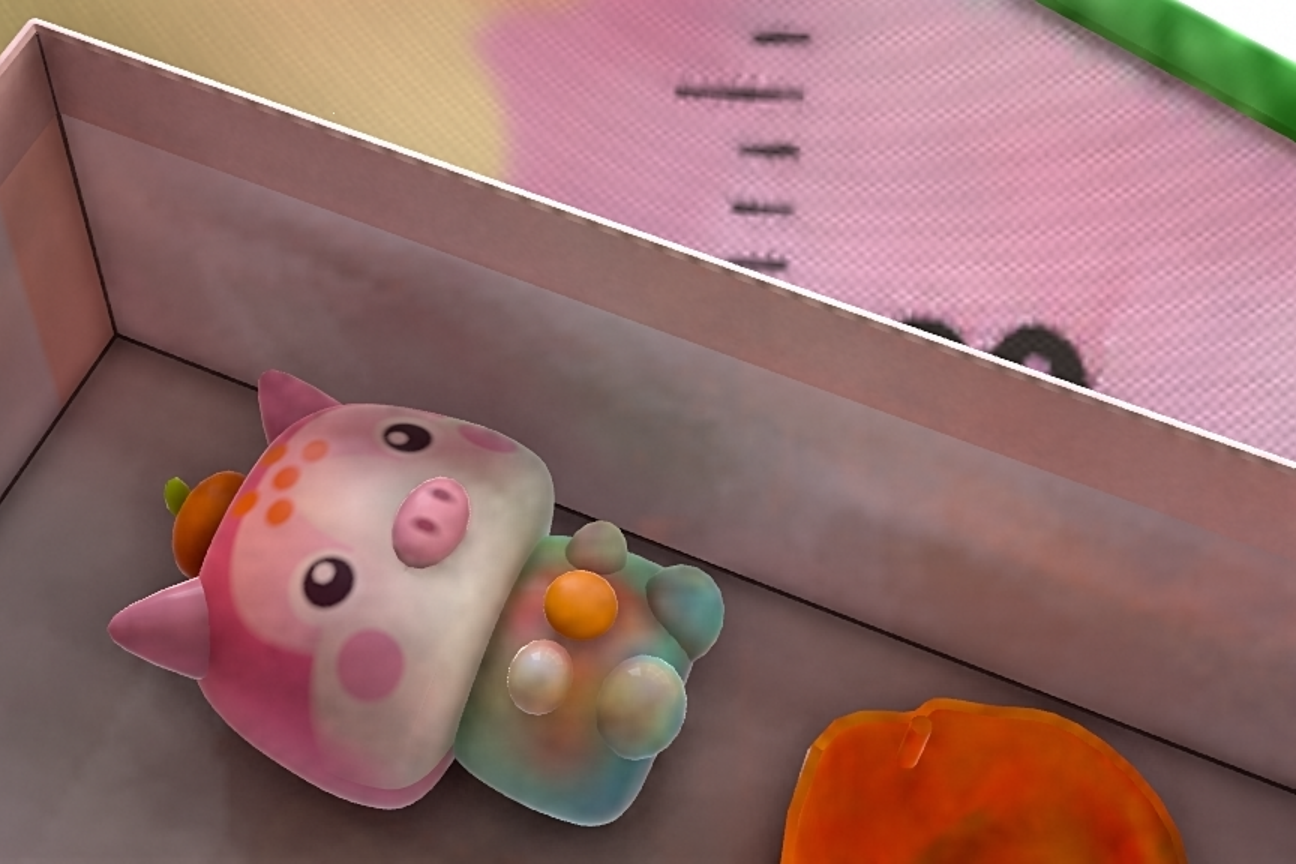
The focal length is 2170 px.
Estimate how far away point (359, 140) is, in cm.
26.2
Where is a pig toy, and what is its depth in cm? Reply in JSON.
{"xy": [461, 632], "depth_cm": 25.5}
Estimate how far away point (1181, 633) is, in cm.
26.8
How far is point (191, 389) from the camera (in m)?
0.321
